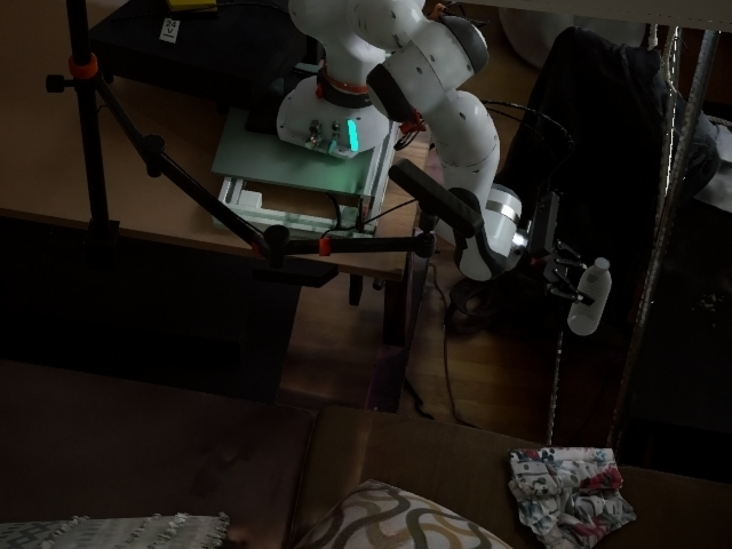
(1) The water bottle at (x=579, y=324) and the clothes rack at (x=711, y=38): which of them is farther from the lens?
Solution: the water bottle
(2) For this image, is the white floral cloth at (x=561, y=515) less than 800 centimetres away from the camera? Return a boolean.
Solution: true
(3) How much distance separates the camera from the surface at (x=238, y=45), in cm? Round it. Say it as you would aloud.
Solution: three hundred eighty centimetres
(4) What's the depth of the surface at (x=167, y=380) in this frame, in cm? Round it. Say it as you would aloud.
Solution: four hundred twenty centimetres
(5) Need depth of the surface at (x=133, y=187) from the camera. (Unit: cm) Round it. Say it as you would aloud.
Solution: three hundred seventy-six centimetres
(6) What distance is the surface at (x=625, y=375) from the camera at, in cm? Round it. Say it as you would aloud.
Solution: three hundred seventy-seven centimetres
